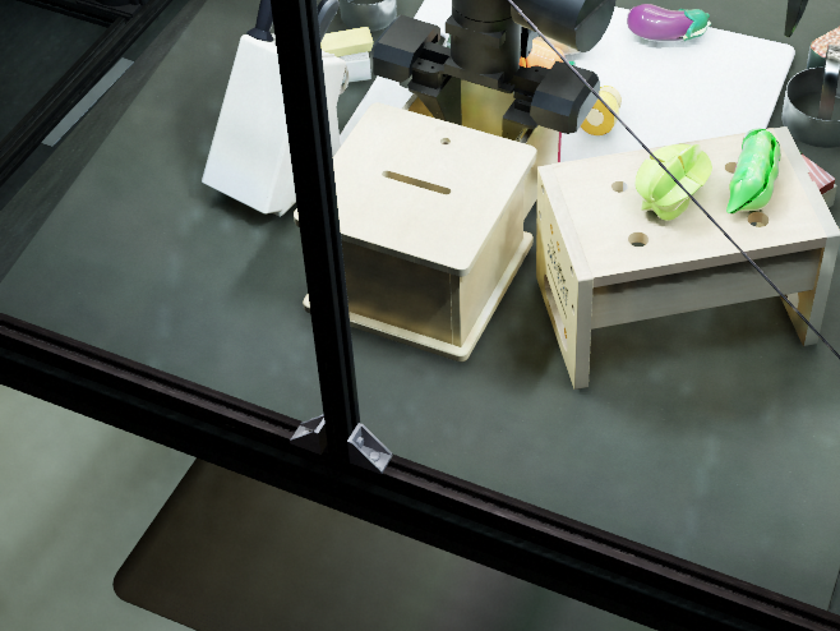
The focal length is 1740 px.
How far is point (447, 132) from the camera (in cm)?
143.0
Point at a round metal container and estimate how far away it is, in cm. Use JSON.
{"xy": [810, 83], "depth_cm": 161.4}
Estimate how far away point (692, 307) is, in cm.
135.2
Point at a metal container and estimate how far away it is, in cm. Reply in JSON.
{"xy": [364, 14], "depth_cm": 167.7}
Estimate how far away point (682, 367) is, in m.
1.403
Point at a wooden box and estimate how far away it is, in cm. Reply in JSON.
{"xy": [418, 242], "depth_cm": 134.5}
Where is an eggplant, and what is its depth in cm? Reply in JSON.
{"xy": [640, 18], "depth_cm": 164.2}
